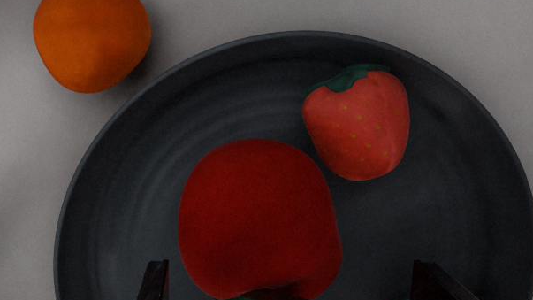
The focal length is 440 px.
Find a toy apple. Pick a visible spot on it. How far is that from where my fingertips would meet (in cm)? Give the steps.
Where the fingertips would meet: at (282, 267), depth ≈ 17.0 cm
Toy apple: at (262, 189), depth ≈ 17.8 cm
Forward = object depth − fingertip depth = 17.8 − 17.0 = 0.8 cm
Right of the fingertips ≈ -0.7 cm
Down from the fingertips ≈ -2.9 cm
Straight-line distance = √(forward² + right² + down²) = √(0.8² + (-0.7)² + (-2.9)²) = 3.1 cm
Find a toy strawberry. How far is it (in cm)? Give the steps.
Position in the image: (374, 99)
Edges: (338, 74), (387, 173)
Size in pixels = √((387 − 338)² + (173 − 74)²) = 110 px
True size ≈ 5.0 cm
Depth = focal length × true size / size in pixels = 440 × 5.0 / 110 = 20.0 cm
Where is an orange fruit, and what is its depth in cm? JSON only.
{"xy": [98, 12], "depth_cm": 19.5}
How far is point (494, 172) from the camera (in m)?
0.228
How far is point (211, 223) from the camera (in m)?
0.183
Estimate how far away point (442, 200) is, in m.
0.250
